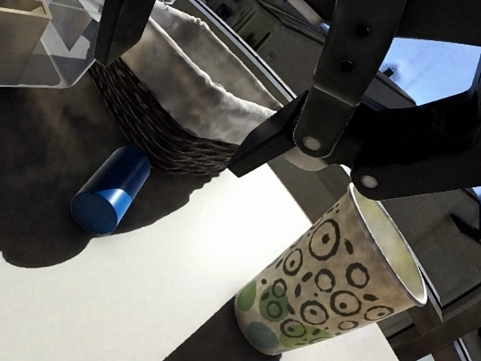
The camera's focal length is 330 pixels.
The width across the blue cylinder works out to 2.8 cm.
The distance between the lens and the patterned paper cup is 18.0 cm.
